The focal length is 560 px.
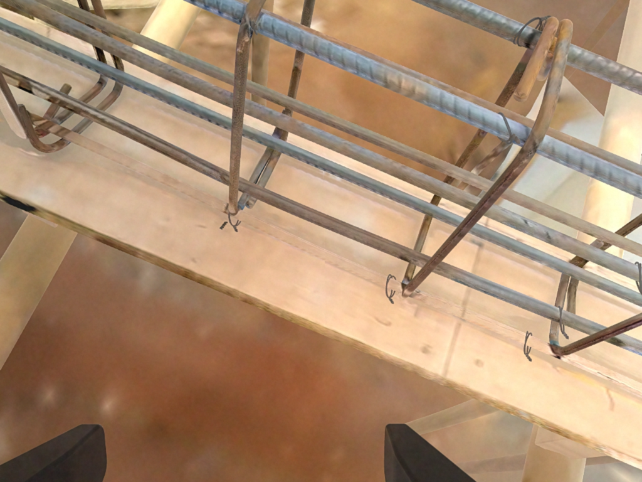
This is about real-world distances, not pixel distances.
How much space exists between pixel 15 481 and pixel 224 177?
403 mm

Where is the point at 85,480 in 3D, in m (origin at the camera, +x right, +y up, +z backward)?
(-0.043, -0.043, -0.102)

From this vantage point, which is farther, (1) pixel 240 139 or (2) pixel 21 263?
(2) pixel 21 263

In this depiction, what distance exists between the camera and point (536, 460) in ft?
2.49

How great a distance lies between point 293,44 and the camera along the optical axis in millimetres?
317

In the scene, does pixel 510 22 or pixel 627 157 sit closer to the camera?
pixel 510 22

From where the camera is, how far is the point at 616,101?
102.4 cm

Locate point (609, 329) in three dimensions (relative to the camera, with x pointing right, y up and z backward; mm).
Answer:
(220, -67, -430)

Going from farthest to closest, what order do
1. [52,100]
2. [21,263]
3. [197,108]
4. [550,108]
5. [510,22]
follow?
[21,263]
[197,108]
[52,100]
[510,22]
[550,108]

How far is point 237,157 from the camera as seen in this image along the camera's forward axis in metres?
0.42

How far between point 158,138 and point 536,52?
0.30 metres

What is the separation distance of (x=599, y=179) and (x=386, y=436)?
263 millimetres

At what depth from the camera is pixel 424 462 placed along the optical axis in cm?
9.2

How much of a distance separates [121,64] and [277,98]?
17.0 centimetres

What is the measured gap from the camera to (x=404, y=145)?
0.48 metres

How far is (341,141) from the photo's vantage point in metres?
0.38

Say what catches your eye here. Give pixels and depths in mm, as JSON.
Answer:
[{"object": "rebar cage", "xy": [375, 69], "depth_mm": 314}]

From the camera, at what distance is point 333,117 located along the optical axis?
481 mm
